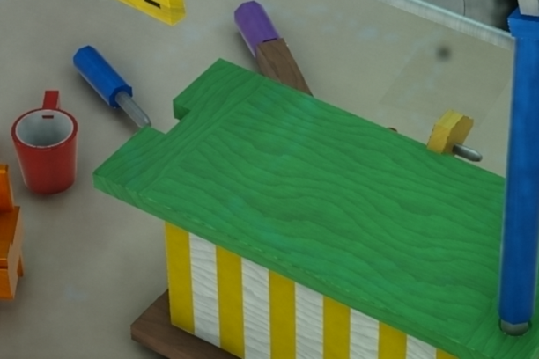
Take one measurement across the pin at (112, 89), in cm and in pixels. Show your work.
Real size ≈ 1.3 cm
Endpoints: (103, 98), (124, 79)
Size in pixels = √((124 - 103)² + (98 - 79)²) = 28 px
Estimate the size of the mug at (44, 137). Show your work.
Real size ≈ 4.4 cm
Endpoints: (44, 95), (44, 194)
Size in pixels = 194 - 95 = 99 px
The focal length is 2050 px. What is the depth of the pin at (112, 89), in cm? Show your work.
Distance = focal length × real size / size in pixels = 2050 × 1.3 / 28 = 95.2 cm
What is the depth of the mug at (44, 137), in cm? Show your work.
Distance = focal length × real size / size in pixels = 2050 × 4.4 / 99 = 91.1 cm
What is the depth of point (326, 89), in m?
0.93
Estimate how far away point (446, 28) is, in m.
0.96
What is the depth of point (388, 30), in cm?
96.1
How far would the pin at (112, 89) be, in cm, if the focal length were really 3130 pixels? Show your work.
Distance = focal length × real size / size in pixels = 3130 × 1.3 / 28 = 145.3 cm
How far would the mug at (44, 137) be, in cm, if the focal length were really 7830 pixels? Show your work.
Distance = focal length × real size / size in pixels = 7830 × 4.4 / 99 = 348.0 cm
